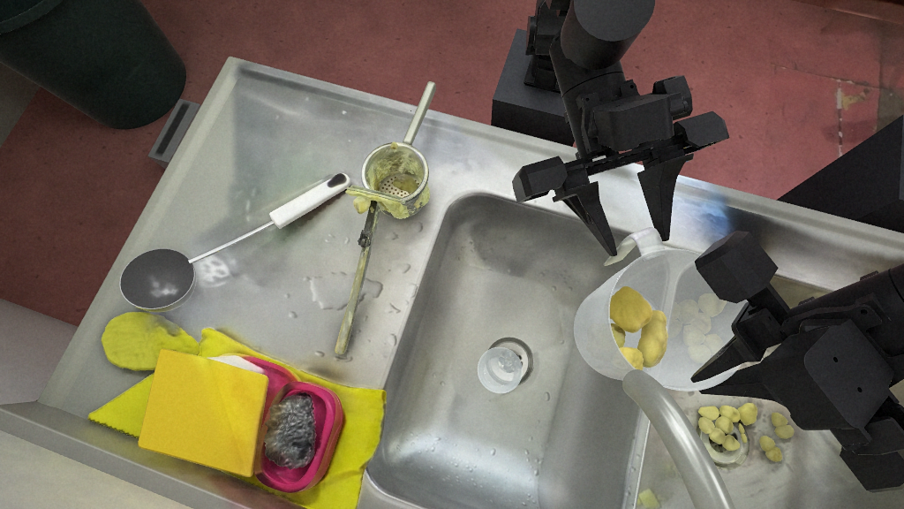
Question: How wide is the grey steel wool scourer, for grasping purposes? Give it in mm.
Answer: 55 mm

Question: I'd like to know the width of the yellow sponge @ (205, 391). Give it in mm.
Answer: 127 mm

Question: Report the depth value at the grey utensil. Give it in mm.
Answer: 614 mm

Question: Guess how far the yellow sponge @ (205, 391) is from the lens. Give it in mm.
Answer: 536 mm

